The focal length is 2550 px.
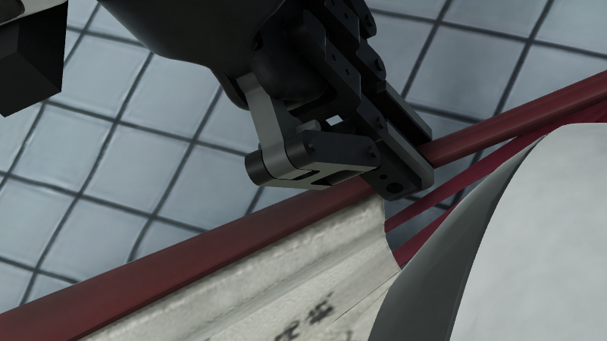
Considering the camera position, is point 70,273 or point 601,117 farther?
point 70,273

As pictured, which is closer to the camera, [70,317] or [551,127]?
[551,127]

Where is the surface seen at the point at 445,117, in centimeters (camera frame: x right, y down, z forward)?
(5.7, -2.1, 102.9)

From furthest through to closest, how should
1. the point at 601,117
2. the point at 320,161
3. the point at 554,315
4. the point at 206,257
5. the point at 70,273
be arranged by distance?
the point at 70,273 > the point at 206,257 > the point at 601,117 > the point at 320,161 > the point at 554,315

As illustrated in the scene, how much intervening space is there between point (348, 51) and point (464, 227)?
0.534 metres

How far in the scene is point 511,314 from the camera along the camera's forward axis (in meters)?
0.390

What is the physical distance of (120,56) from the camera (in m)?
1.146

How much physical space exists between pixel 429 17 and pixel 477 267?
0.659 metres

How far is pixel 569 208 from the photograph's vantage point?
401 mm

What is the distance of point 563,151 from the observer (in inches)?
16.35

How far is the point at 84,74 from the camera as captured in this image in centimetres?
115.2

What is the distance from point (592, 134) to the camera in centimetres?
42.0

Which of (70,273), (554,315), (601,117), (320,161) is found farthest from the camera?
(70,273)

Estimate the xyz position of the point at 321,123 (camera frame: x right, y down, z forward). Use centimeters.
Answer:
(0.7, -1.8, 94.6)

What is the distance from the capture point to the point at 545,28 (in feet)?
3.353

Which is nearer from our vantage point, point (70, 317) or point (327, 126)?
point (327, 126)

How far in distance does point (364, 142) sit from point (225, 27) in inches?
3.27

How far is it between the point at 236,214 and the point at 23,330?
10.1 centimetres

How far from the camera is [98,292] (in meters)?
1.048

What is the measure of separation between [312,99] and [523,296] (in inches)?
20.74

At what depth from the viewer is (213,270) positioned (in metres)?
1.019

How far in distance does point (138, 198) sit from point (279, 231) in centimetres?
11.2

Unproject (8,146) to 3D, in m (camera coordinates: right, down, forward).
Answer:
(-0.134, -0.011, 1.156)
